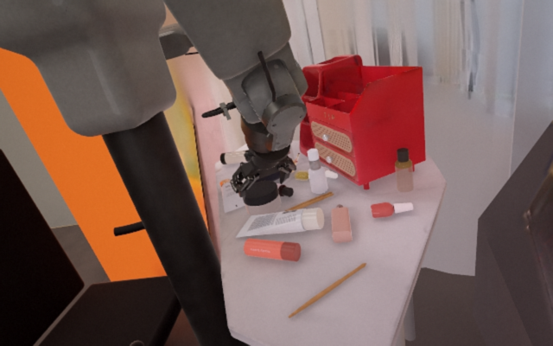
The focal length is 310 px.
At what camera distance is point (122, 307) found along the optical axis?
3.205 feet

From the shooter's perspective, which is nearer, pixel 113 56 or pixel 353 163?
pixel 113 56

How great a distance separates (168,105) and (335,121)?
0.358m

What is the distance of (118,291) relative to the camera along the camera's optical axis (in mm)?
1055

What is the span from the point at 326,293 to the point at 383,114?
367 millimetres

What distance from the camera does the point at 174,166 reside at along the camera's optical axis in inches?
26.13

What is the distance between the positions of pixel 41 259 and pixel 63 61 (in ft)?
2.470

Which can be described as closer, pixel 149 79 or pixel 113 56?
pixel 113 56

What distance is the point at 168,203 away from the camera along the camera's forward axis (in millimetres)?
663

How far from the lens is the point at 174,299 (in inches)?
37.85

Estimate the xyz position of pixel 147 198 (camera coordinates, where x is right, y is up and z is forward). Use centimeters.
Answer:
(-26.8, -5.3, 64.8)

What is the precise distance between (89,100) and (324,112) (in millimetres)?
459

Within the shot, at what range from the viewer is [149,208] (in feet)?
2.155

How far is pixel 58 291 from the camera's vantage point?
3.295ft

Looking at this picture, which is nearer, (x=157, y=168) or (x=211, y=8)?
(x=211, y=8)

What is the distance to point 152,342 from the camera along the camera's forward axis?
32.79 inches

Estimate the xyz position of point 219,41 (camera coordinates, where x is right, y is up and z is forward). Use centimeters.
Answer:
(-5.3, 12.3, 29.4)

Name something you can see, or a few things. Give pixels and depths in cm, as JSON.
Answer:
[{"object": "clear oil bottle", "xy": [403, 186], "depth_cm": 64.4}, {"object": "red nail polish bottle", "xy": [386, 208], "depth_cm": 57.8}, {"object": "large white tube", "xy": [288, 225], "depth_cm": 59.0}, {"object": "small pink bottle", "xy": [343, 231], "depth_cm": 53.9}, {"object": "round jar", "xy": [273, 207], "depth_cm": 68.9}]
